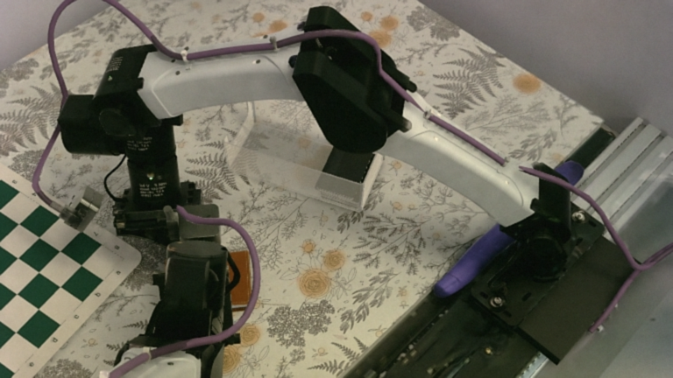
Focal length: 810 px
What is the range offset of the spot at pixel (527, 93) behind the spot at pixel (669, 6)?
Answer:
17.4 centimeters.
Distance, the spot at pixel (520, 23) to the spot at pixel (109, 122)?
Answer:
68.4 centimeters.
From where this photo was taken, how far away is the spot at pixel (520, 23)?
Answer:
124.1 centimeters.
Say the depth of the spot at pixel (109, 122).
Answer:
83.6 centimeters.
From this vantage point, how far off is the spot at pixel (320, 344)?
Answer:
97.0 centimeters.
what depth is the spot at pixel (116, 218) at
Answer:
92.0 centimeters.
depth of the spot at pixel (342, 292)
Answer:
101.0 centimeters.
From the spot at pixel (669, 6), how far is the spot at pixel (320, 344)?
Answer:
61.7 centimeters.
